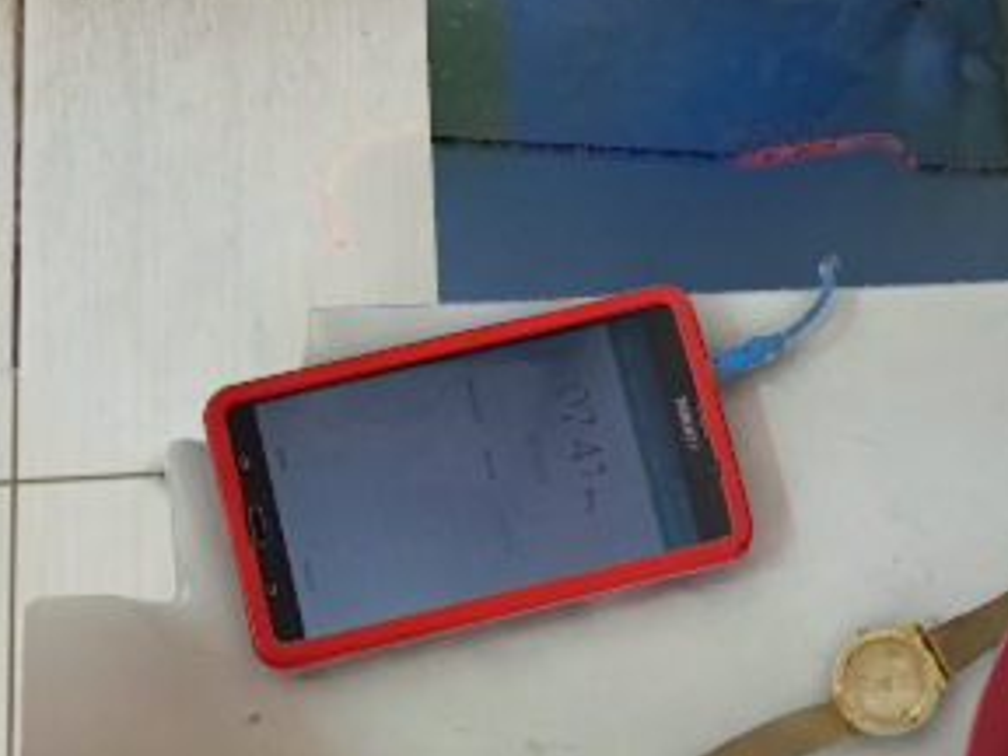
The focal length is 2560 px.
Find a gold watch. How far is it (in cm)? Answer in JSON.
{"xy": [908, 680], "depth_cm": 91.8}
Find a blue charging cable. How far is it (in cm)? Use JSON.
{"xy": [736, 358], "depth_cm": 94.5}
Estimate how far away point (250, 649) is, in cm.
92.5
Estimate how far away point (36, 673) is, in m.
0.921
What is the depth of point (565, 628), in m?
0.929
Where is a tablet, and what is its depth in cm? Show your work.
Position in the image: (575, 397)
Edges: (227, 536), (723, 414)
Size in the image = sqrt((723 - 227)^2 + (536 - 414)^2) = 511 px
Real size ≈ 18.5 cm
Distance from the camera = focal length * real size / size in the image = 2560 * 18.5 / 511 = 92.7 cm
